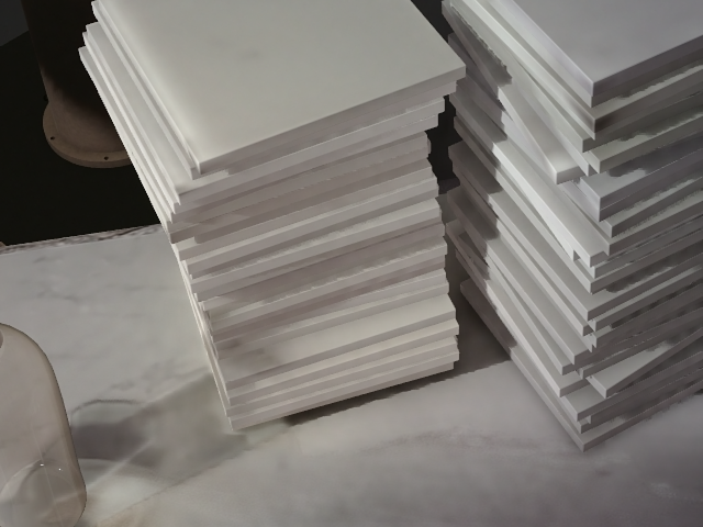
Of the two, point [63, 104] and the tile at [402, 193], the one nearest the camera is the tile at [402, 193].
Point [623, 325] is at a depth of 78 cm.
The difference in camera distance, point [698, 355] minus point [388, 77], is 14 cm.
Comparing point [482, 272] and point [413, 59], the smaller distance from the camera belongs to point [413, 59].
